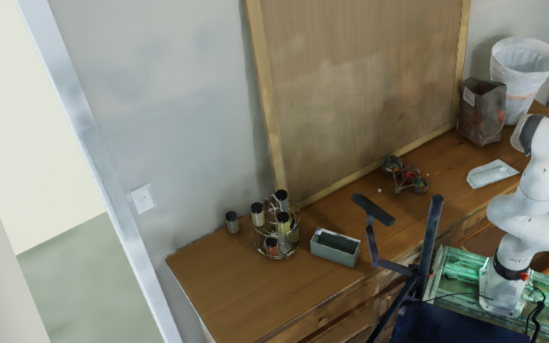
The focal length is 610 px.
The z-distance from the camera to the bag seen at column 477, row 116 is 2.50 metres.
Relative to the camera, the wire spice rack seen at column 283, row 244 sits at a depth of 2.31 metres.
The camera's distance to the light blue towel seen at column 490, row 175 comes out to 2.45 metres.
Looking through the camera, pixel column 411, row 129 is about 2.53 metres away.
Comparing pixel column 509, row 322 with the measuring cups seen at column 390, row 160, the object at greater depth is the measuring cups seen at column 390, row 160.
